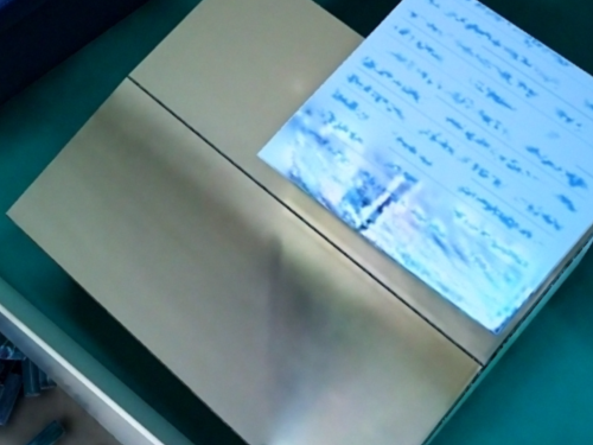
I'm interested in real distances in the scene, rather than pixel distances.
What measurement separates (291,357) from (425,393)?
0.091m

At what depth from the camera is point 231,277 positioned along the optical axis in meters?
0.624

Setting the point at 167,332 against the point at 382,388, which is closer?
the point at 382,388

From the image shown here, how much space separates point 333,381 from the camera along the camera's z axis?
59.2cm

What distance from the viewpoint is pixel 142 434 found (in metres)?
0.474

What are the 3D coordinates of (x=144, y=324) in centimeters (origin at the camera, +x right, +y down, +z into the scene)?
(-10.5, 7.0, 62.7)

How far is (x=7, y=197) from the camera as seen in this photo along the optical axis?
804mm

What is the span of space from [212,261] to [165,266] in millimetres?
34

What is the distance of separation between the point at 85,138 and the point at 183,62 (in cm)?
9.1

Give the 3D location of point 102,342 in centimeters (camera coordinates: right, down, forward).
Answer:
(-16.0, 9.9, 75.4)

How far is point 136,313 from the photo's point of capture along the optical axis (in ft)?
2.067

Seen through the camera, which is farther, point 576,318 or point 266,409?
point 576,318

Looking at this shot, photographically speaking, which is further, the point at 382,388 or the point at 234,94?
the point at 234,94

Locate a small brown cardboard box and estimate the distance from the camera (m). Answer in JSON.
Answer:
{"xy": [298, 293], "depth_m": 0.612}

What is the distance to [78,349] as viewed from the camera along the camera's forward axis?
0.739m

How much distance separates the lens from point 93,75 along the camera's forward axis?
830 millimetres

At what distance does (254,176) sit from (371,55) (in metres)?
0.123

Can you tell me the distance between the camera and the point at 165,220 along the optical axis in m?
0.643
